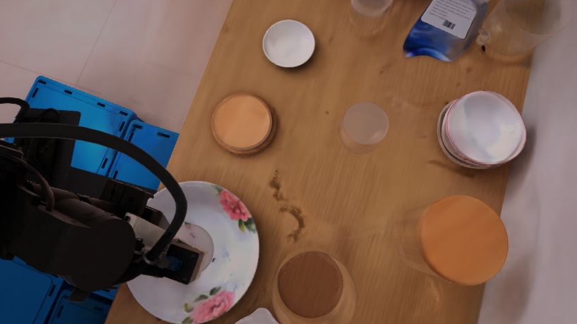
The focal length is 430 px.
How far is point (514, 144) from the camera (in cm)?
61.4
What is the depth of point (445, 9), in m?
0.695
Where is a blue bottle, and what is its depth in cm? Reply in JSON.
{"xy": [449, 25], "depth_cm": 68.8}
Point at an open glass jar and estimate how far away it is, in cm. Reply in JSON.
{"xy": [319, 273], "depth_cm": 63.8}
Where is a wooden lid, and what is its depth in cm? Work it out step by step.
Location: (254, 125)
Edge pixels: (221, 145), (266, 100)
Size in the image = √((266 − 221)² + (145 − 100)²) = 64 px
True size ≈ 10.4 cm
Distance from the camera = focal length × true size / size in the image = 430 × 10.4 / 64 = 69.9 cm
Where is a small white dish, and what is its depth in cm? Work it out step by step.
Location: (288, 34)
Edge pixels: (262, 43), (315, 43)
Size in the image = 315 − 262 = 53 px
True size ≈ 8.8 cm
Distance from the camera = focal length × true size / size in the image = 430 × 8.8 / 53 = 71.4 cm
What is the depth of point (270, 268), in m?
0.645
